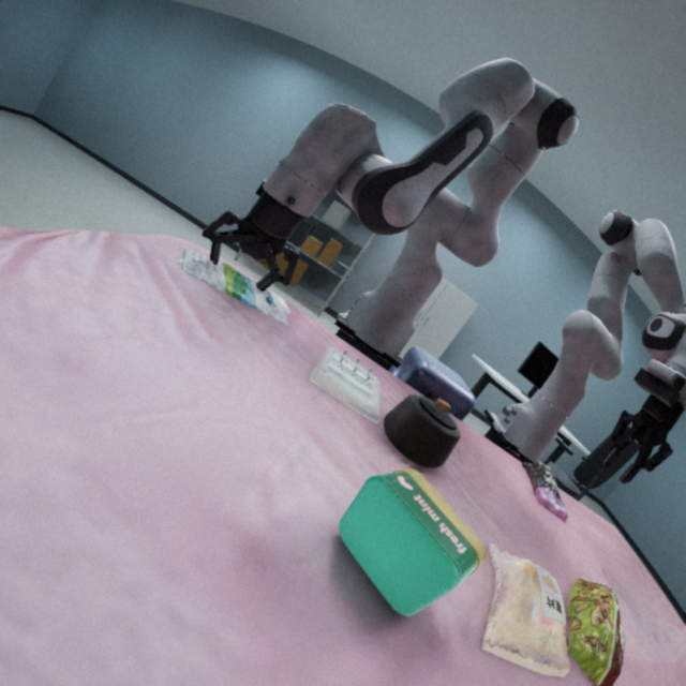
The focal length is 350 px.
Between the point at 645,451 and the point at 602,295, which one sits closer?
the point at 645,451

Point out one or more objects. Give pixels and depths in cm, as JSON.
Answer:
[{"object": "black pot", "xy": [419, 442], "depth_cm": 38.3}]

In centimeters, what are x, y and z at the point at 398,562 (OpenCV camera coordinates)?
(3.1, 12.5, 17.4)

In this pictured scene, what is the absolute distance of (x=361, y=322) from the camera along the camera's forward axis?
0.774 metres

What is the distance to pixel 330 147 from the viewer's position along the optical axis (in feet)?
1.415

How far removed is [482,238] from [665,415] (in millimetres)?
515

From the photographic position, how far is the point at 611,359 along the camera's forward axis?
71.8 centimetres

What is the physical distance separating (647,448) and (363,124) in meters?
0.697

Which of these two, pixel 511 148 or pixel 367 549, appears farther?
pixel 511 148

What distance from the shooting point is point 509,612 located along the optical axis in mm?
205

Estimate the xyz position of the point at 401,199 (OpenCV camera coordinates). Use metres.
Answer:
(0.075, -0.184, 0.426)

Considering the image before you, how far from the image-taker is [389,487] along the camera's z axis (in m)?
0.180

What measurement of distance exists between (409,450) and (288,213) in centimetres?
35.9

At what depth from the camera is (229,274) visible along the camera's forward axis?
53.3cm

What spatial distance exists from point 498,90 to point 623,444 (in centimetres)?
64.8

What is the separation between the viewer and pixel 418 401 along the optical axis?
418 mm

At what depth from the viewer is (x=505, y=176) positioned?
621mm
